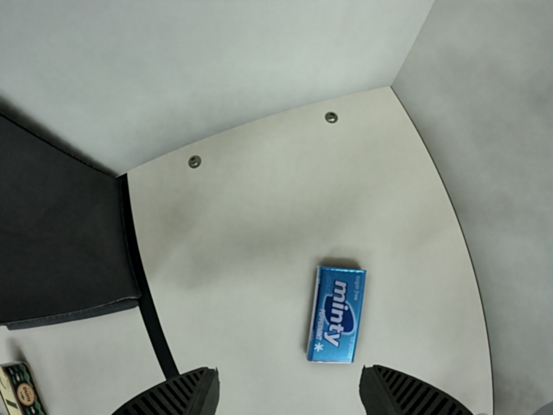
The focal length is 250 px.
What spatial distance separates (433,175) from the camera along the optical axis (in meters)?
0.220

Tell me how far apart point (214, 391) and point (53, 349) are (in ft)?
0.885

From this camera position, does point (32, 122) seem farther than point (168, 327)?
No

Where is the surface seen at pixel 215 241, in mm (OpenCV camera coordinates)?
(-53, 30, 213)

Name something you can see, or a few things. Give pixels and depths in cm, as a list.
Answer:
- blue box (345,313): 18.0 cm

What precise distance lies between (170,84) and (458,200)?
26.9cm

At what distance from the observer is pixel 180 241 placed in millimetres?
214

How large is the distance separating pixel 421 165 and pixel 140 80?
0.254m

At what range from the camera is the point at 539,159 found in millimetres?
99

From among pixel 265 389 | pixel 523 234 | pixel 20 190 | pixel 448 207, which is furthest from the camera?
pixel 448 207

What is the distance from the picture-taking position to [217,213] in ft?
0.716

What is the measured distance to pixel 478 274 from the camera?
0.632ft

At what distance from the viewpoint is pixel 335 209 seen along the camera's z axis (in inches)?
8.49

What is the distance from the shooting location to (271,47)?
153 mm

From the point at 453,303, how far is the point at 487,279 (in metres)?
0.042

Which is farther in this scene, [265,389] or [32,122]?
[265,389]

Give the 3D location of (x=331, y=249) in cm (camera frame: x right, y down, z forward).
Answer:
(4.6, 3.6, 20.8)

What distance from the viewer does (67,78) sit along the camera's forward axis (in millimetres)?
103
